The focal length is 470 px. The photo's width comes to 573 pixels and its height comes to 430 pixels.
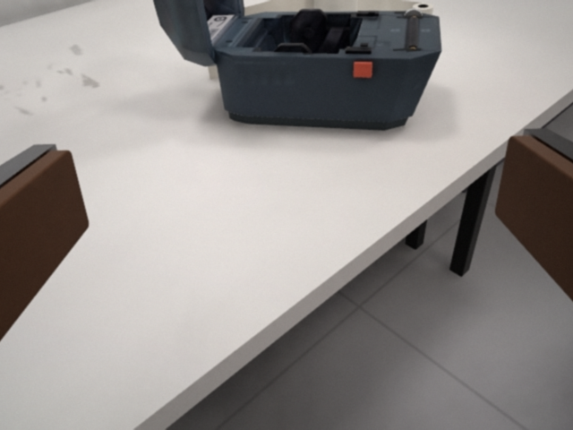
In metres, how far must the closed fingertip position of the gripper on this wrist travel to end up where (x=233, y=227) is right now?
0.335

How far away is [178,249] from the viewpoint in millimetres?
398

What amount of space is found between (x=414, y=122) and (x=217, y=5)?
28.3 centimetres

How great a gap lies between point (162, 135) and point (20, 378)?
12.21 inches

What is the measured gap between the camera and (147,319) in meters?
0.344

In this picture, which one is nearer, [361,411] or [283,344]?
[361,411]

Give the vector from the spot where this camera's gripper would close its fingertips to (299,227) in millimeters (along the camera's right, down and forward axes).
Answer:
(11, 17, 325)

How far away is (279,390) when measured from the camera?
106.7cm

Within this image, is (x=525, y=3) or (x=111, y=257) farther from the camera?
(x=525, y=3)

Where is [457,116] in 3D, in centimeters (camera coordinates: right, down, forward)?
(19.5, -11.2, 53.1)

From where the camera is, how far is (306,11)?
56.1 centimetres

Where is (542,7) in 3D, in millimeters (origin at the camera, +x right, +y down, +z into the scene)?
(422, -343, 774)

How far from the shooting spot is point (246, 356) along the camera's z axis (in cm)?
33.2

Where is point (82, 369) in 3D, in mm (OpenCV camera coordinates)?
(-138, 105, 316)

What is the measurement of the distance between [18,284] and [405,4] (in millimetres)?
718

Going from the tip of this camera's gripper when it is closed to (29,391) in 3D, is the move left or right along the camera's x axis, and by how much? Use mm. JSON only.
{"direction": "left", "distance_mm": 169}

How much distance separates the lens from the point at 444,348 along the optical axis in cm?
111.8

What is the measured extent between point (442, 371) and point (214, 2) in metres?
0.912

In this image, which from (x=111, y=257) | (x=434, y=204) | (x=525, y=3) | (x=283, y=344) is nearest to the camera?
(x=111, y=257)

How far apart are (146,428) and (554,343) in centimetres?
110.2

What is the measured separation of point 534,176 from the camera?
71 millimetres

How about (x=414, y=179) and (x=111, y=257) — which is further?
(x=414, y=179)

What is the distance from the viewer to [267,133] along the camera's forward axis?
1.750 ft

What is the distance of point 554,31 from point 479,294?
0.729 meters

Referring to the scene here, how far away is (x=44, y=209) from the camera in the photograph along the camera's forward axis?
0.231ft

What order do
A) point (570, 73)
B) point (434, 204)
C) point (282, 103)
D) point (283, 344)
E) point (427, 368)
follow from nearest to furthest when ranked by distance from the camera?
point (434, 204)
point (282, 103)
point (570, 73)
point (427, 368)
point (283, 344)

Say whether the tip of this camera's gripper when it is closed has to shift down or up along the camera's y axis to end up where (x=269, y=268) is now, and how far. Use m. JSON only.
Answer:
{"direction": "down", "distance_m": 0.049}
